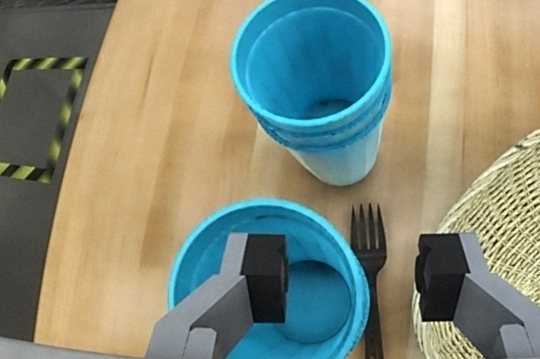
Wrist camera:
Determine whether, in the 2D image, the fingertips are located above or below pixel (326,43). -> below
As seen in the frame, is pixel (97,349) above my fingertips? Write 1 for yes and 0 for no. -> 0
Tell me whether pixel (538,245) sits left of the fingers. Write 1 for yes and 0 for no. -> 0
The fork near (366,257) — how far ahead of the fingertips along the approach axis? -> about 155 mm
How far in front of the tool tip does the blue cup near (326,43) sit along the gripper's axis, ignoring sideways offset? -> about 173 mm
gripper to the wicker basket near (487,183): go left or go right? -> right
